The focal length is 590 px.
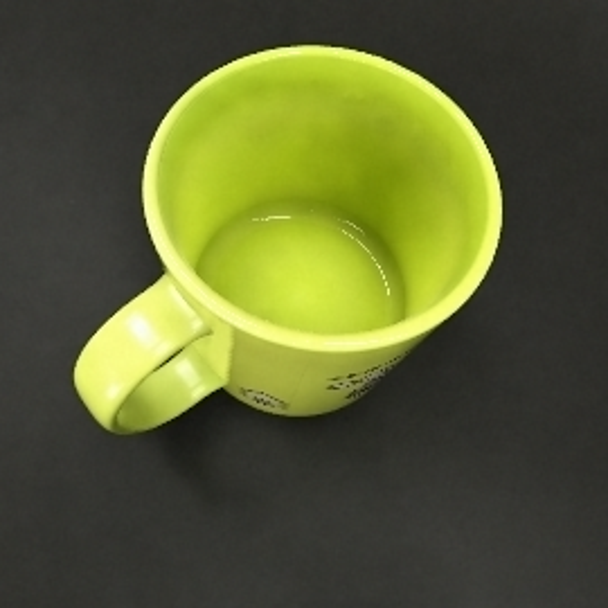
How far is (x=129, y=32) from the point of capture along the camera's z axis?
271 millimetres

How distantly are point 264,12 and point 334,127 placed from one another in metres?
0.142

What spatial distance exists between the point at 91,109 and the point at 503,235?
0.191 m

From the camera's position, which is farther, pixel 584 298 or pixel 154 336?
pixel 584 298

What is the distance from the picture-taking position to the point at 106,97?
0.255 meters

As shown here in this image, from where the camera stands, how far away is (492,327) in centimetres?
23.3

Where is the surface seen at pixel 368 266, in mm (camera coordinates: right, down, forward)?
(24, -14, 225)

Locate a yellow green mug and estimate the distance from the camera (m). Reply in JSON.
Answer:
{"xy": [284, 269], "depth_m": 0.220}

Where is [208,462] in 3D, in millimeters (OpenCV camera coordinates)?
(-34, 56, 204)

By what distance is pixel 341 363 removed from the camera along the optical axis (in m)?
0.134

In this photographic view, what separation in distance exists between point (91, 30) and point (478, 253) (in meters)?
0.237

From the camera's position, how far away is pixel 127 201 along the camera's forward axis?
0.237m

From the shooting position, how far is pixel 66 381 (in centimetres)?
20.9

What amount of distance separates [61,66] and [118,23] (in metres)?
0.038

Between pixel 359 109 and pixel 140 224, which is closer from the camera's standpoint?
pixel 359 109

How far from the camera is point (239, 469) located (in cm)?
20.4

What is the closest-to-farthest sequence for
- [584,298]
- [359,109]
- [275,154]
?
[359,109]
[275,154]
[584,298]

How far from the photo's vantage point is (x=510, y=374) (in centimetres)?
22.6
